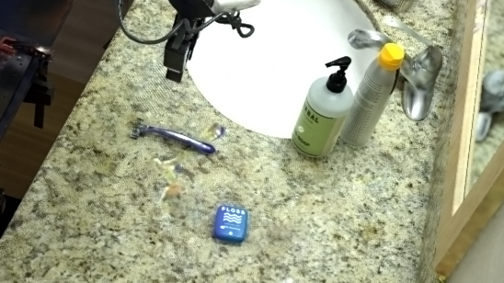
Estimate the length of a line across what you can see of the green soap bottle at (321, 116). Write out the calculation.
Real span ≈ 6.7 cm
Endpoints: (301, 108), (342, 126)
Apparent span = sqrt((342 - 301)^2 + (126 - 108)^2) = 45 px
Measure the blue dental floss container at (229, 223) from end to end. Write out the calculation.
Real span ≈ 5.2 cm
Endpoints: (228, 241), (234, 206)
Apparent span = sqrt((234 - 228)^2 + (241 - 206)^2) = 36 px
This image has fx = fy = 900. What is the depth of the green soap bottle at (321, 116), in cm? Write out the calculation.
Depth = focal length * real span / apparent span = 900 * 6.7 / 45 = 134.0 cm
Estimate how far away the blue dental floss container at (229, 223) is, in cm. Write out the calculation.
Depth = focal length * real span / apparent span = 900 * 5.2 / 36 = 130.0 cm
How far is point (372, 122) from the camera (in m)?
1.374
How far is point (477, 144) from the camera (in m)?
1.226
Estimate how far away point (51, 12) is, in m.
1.606
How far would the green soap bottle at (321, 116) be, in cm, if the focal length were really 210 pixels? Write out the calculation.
Depth = focal length * real span / apparent span = 210 * 6.7 / 45 = 31.3 cm
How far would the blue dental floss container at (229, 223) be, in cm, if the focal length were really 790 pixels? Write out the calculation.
Depth = focal length * real span / apparent span = 790 * 5.2 / 36 = 114.1 cm
